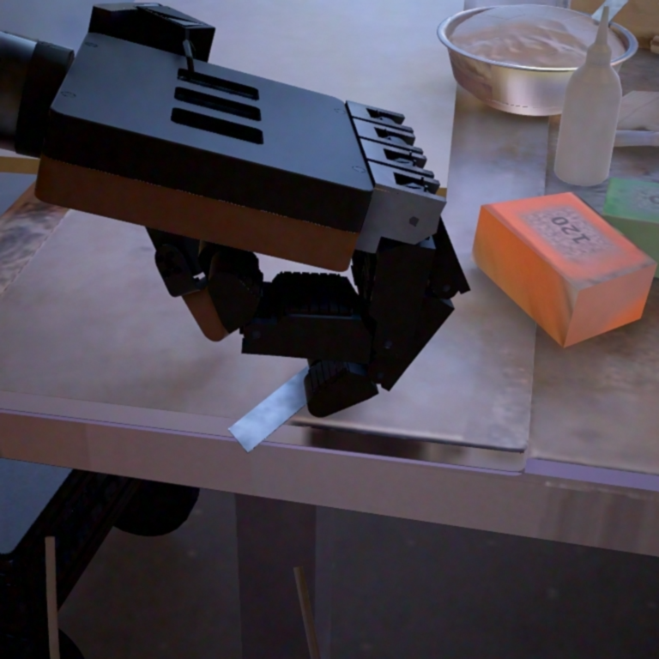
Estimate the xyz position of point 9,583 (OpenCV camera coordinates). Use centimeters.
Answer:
(-29.2, 23.2, 101.0)

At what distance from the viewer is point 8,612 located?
1048mm

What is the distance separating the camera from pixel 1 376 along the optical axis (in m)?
0.55

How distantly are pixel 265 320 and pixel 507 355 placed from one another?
183 millimetres

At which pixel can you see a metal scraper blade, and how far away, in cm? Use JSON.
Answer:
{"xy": [264, 419], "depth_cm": 52.2}

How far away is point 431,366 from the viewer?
0.56 meters

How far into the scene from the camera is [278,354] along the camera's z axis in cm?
43.5

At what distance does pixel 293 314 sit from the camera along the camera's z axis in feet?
1.41

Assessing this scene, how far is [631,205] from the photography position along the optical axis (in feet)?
2.15

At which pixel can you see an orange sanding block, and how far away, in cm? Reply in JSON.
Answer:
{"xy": [582, 290], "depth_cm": 56.2}

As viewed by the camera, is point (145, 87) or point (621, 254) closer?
point (145, 87)

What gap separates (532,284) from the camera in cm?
59.6

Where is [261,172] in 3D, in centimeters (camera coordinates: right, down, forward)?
(-2.4, -5.6, 39.2)

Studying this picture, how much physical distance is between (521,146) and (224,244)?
43.7cm

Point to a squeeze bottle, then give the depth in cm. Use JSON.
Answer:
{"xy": [601, 110], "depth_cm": 71.6}

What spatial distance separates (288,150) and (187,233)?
5.1 cm

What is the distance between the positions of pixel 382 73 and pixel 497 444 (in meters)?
0.44

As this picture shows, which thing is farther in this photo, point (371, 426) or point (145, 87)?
point (371, 426)

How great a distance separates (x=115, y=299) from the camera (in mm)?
611

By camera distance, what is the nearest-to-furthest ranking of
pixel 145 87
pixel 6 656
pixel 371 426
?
1. pixel 145 87
2. pixel 371 426
3. pixel 6 656
